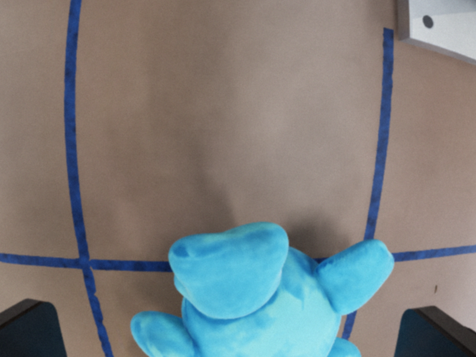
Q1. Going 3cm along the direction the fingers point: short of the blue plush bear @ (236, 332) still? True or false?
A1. true

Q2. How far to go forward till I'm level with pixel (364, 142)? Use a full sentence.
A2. The gripper's remaining advance to be level with pixel (364, 142) is 16cm.

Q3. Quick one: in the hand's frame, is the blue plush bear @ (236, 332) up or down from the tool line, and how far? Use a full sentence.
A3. The gripper's vertical error to the blue plush bear @ (236, 332), expressed in its own frame, is 4cm down.

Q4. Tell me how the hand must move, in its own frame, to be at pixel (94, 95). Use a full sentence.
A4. The displacement from the fingertips to pixel (94, 95) in the end-effector frame is 11cm to the left, 10cm up and 13cm forward.

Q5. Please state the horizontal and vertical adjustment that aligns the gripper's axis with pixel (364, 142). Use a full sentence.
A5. Aligning the claw with pixel (364, 142) in the gripper's frame takes 10cm to the right and 7cm up.

